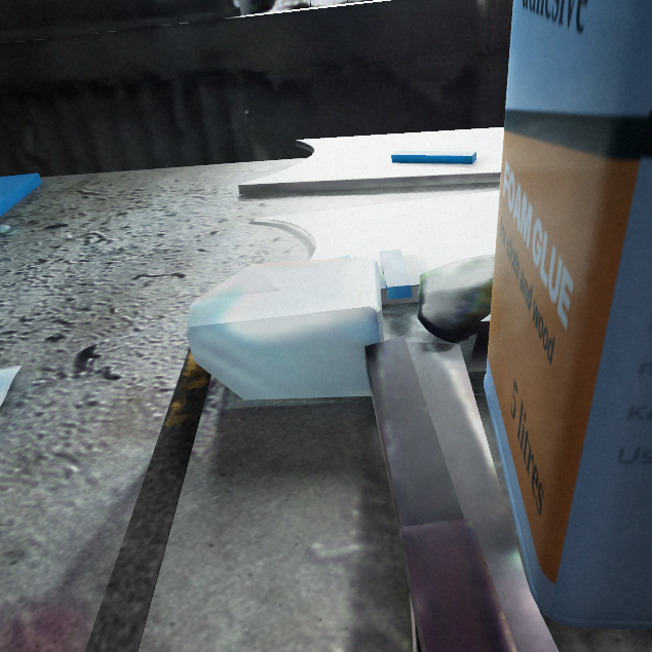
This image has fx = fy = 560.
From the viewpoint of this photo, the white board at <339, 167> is 0.74m away.
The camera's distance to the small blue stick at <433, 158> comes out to 0.71m.
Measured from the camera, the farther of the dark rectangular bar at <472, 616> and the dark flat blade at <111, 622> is the dark flat blade.
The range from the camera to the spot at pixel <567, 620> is 0.22m.
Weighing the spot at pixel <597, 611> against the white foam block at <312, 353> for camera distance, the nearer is the spot at pixel <597, 611>.
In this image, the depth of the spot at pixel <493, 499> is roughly 0.25m.
